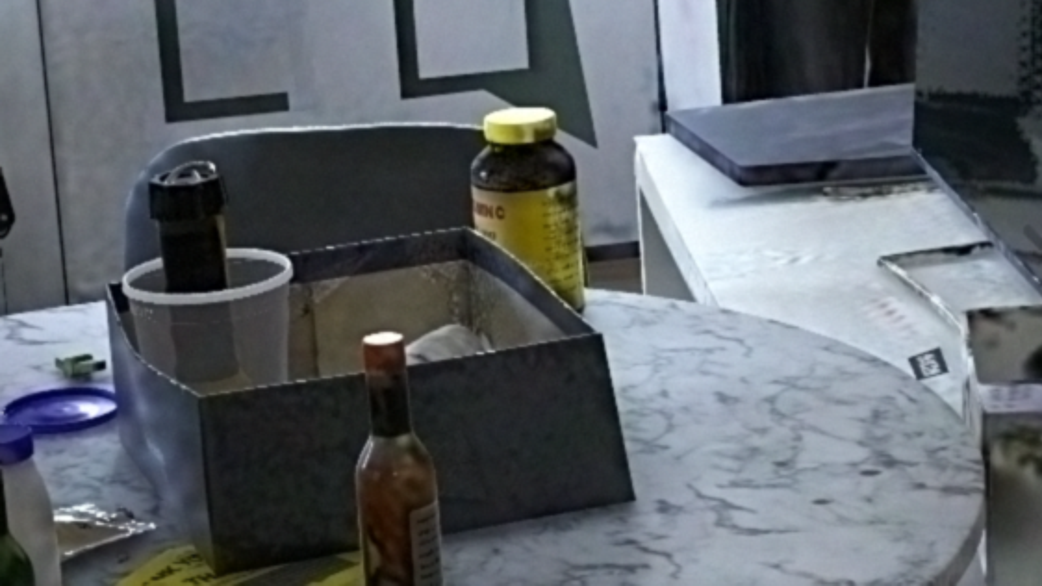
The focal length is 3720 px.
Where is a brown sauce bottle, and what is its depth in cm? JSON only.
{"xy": [403, 483], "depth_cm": 223.6}
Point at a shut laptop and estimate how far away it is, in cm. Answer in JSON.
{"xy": [824, 140], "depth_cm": 382.9}
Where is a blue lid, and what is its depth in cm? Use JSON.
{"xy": [76, 416], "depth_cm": 269.3}
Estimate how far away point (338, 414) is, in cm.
236.3
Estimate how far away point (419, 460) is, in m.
2.245
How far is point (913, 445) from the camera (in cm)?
253.7
